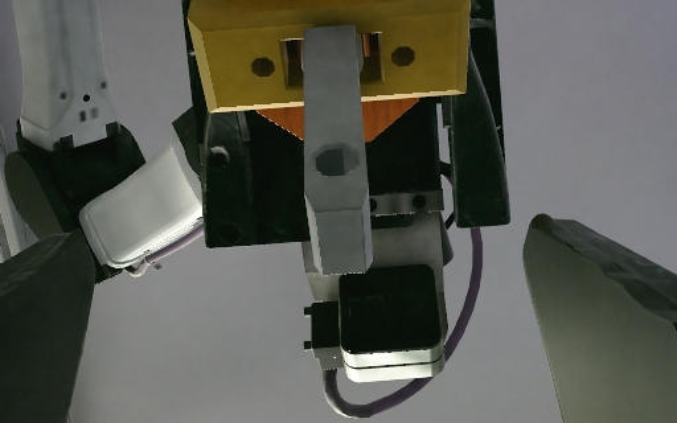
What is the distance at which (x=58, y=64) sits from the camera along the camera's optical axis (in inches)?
22.98

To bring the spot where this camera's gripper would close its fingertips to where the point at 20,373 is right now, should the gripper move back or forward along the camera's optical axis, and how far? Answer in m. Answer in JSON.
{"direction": "back", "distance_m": 0.026}

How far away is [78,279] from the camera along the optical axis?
0.468 ft

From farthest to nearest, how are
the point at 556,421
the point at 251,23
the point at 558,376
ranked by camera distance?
the point at 556,421 > the point at 251,23 > the point at 558,376

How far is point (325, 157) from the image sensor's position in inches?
6.27

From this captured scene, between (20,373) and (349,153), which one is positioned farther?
(349,153)

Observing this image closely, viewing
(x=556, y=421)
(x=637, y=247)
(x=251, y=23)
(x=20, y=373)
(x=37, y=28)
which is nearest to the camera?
(x=20, y=373)

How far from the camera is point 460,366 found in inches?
42.51

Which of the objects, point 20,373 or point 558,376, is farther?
point 558,376

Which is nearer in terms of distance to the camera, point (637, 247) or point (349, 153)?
point (349, 153)

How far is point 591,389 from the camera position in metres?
0.122

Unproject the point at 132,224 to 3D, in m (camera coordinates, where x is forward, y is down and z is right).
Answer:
(0.574, 0.009, -0.147)

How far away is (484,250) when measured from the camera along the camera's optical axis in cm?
100.8

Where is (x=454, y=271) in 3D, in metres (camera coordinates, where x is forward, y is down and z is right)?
(1.022, 0.076, 0.147)

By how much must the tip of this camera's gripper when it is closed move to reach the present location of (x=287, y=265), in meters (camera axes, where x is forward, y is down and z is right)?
(0.888, 0.067, -0.060)

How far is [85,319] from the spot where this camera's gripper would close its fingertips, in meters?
0.044

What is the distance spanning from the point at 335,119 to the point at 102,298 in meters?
0.965

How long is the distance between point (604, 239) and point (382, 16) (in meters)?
0.082

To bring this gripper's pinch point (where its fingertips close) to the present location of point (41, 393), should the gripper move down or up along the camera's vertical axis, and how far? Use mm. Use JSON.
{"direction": "down", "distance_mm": 27}

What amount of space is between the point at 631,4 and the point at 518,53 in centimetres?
12.9

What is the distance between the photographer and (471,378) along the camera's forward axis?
1.087 meters

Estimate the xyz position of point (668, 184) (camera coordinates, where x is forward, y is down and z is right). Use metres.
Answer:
(0.960, -0.032, 0.393)

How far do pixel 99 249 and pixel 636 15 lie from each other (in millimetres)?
627

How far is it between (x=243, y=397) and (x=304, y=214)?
2.768 feet

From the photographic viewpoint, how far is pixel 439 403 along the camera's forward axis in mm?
1106

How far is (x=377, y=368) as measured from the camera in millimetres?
326

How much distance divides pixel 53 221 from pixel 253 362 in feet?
1.749
